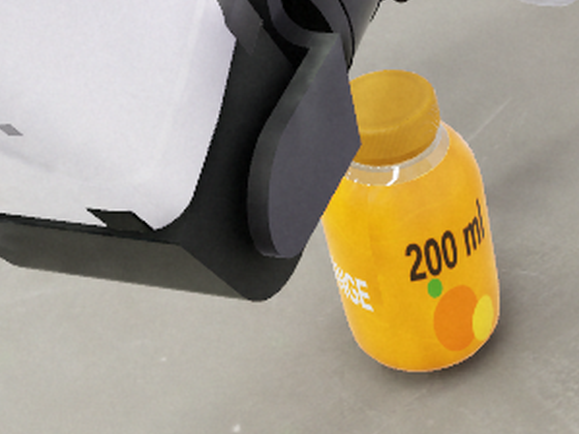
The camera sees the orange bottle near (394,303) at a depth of 0.51 m.
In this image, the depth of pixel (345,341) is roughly 0.56 m.
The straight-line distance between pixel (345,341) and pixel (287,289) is 0.04 m.
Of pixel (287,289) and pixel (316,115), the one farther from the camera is pixel (287,289).
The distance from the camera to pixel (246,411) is 0.54 m.
